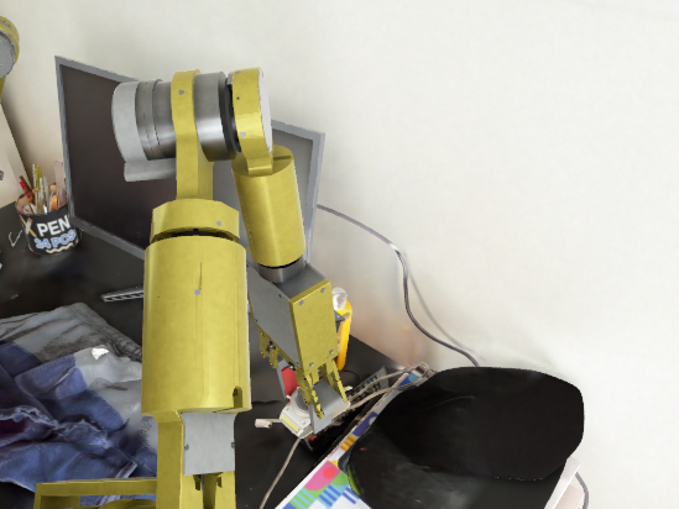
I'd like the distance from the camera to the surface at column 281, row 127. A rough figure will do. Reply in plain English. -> Close to 28 inches.
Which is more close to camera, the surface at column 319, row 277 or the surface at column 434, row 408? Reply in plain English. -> The nearer one is the surface at column 319, row 277.
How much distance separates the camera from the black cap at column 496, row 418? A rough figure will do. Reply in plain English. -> 26 inches.
